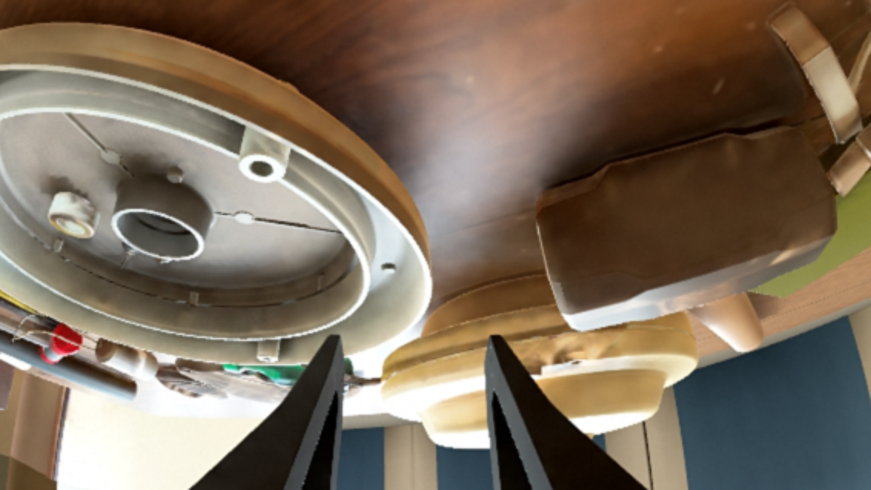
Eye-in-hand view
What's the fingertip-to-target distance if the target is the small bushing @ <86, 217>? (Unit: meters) 0.134 m.
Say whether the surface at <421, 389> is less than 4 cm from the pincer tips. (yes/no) No.
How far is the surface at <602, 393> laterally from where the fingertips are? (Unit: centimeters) 8.3 cm to the right.
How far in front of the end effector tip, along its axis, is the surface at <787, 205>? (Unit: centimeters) 1.1 cm.
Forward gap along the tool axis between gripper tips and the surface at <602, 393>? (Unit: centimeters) 2.5 cm.
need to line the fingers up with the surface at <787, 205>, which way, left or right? Right.
